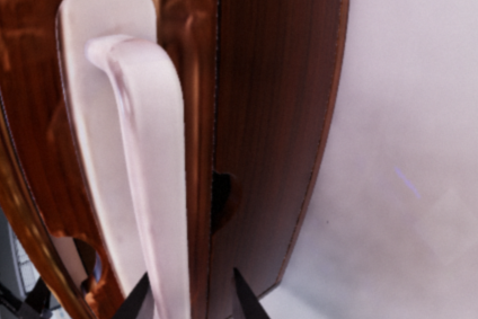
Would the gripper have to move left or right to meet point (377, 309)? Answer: right
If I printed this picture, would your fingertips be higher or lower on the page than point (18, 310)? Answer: higher
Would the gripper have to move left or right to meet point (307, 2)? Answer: right
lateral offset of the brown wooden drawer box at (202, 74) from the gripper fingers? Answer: 0.4cm right
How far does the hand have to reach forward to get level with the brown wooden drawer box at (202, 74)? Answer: about 4.0cm
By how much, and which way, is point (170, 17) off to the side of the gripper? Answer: 0.7cm left
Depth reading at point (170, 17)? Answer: about 7.6cm
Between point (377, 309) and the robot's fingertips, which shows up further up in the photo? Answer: the robot's fingertips
